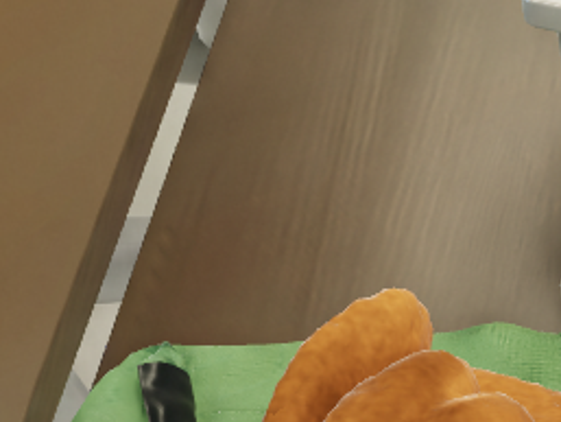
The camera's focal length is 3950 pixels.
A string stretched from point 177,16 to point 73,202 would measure 0.10 m.
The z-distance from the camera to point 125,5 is 1.12 m.
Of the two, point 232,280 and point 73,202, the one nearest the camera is point 73,202.
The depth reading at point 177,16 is 1.11 m.
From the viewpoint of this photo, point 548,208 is 1.23 m away.
